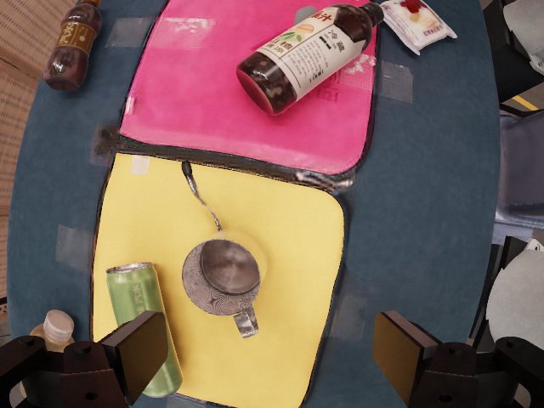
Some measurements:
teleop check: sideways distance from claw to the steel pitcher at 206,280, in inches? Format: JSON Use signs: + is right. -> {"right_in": -2.7}
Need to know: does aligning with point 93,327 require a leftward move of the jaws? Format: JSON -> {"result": true}
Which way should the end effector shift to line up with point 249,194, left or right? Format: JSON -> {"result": "left"}
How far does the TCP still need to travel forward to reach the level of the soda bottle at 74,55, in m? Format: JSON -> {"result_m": 0.138}
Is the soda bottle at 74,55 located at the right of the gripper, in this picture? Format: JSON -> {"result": false}
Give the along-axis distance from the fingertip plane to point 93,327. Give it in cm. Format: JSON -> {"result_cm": 18.3}
